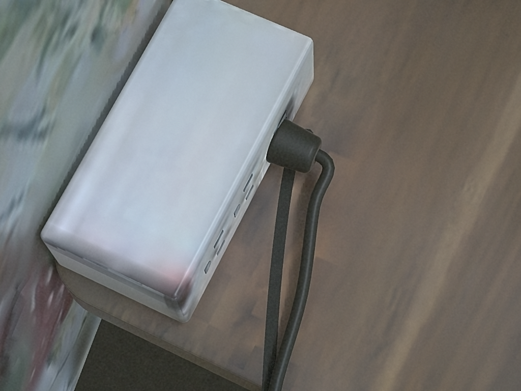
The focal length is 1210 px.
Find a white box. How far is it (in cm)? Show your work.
Position in the image: (161, 142)
Edges: (160, 312), (313, 44)
Size in the image = √((313 - 160)² + (312 - 44)²) = 309 px
Real size ≈ 14.2 cm
Distance from the camera = focal length · real size / size in the image = 1210 · 14.2 / 309 = 55.6 cm
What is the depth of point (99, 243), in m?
0.53
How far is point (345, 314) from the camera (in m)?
0.57
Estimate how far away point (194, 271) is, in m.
0.53
